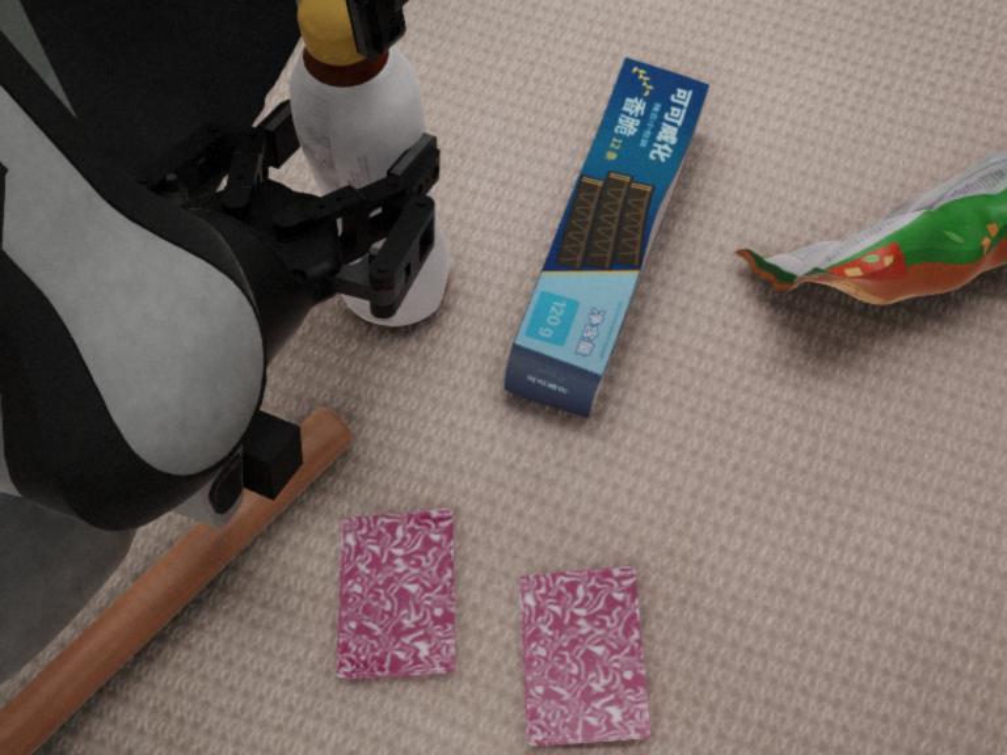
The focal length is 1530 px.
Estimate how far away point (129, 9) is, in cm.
107.9
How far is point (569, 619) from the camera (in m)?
0.75
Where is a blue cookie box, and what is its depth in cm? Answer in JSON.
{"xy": [615, 214], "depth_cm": 81.5}
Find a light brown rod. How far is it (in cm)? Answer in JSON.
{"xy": [193, 561], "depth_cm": 75.6}
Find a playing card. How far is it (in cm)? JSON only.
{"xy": [390, 606], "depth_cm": 75.8}
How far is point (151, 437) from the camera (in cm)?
44.6
